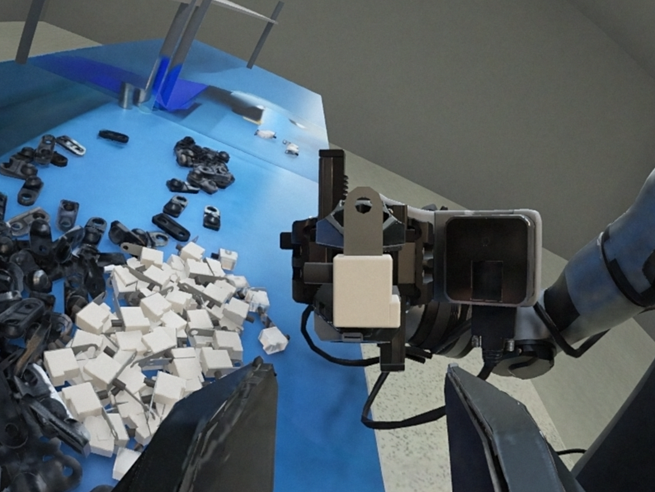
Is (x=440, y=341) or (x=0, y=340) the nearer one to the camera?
(x=0, y=340)

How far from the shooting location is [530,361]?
0.294 metres

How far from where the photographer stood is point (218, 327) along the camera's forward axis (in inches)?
12.39

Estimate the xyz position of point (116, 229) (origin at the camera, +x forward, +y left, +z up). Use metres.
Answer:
(0.332, 0.183, 0.012)

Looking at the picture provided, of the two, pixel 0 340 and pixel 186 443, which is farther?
pixel 0 340

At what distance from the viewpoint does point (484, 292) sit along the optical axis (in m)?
0.193

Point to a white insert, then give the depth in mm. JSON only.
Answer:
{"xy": [359, 265], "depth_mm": 98}

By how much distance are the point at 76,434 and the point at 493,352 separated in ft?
0.683

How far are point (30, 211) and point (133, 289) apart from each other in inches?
5.02

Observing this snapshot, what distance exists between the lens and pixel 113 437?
191mm

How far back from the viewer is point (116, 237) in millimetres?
332

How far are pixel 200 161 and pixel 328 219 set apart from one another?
48.3 cm

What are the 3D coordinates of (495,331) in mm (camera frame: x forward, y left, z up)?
(191, -81, -43)

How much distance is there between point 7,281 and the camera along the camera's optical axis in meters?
0.209

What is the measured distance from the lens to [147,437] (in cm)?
20.5

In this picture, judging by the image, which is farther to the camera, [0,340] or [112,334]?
[112,334]

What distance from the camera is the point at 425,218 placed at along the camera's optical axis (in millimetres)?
206

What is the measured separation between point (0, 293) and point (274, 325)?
0.215 metres
